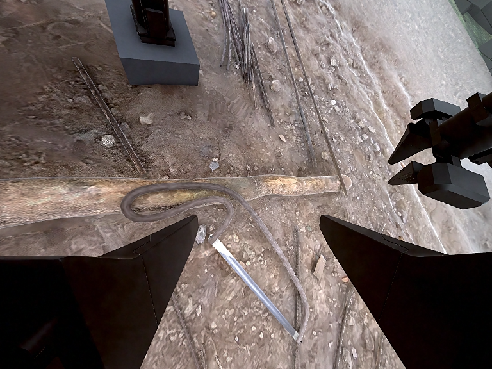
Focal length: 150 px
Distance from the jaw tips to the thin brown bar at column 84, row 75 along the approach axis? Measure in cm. 24.4cm
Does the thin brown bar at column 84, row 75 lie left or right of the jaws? left
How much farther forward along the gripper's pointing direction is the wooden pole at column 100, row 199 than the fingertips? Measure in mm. 69mm
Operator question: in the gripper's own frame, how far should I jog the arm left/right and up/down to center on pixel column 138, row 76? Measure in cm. left 22.4cm / up 18.1cm
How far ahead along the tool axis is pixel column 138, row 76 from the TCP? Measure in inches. 10.2in
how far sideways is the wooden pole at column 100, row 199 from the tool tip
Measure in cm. left 17.7cm
